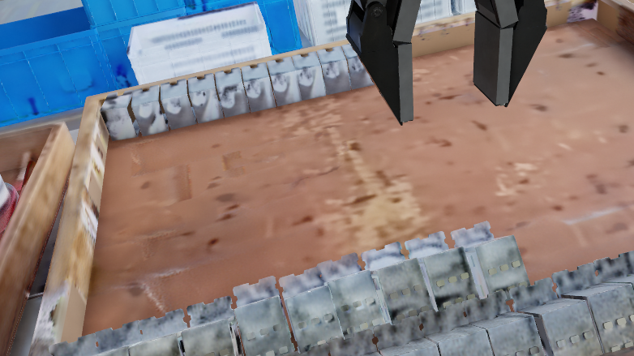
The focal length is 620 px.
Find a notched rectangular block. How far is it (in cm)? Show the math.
Pixel: (203, 95)
Edge pixels: (199, 79), (211, 120)
Apparent size = √((211 − 199)² + (120 − 79)²) = 43 px
True size ≈ 3.7 cm
Distance from the camera = focal length × true size / apparent size = 620 × 3.7 / 43 = 53.3 cm
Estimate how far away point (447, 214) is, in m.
0.41
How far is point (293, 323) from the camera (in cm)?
30.1
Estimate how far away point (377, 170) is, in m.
0.46
